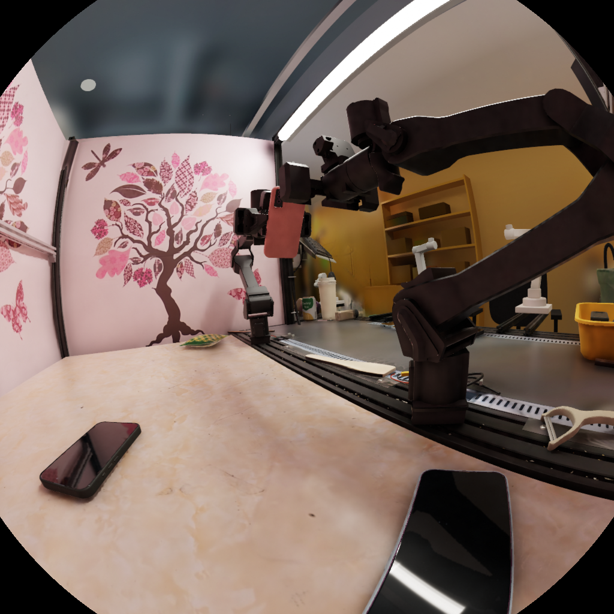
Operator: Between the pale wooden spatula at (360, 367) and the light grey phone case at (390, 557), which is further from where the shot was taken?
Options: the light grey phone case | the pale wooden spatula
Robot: the pale wooden spatula
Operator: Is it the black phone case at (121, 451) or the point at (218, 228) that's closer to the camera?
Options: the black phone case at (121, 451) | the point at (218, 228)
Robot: the black phone case at (121, 451)
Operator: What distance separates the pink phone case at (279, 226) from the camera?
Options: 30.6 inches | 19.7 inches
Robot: 19.7 inches
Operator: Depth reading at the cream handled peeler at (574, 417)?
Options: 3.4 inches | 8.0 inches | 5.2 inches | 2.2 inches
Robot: 5.2 inches
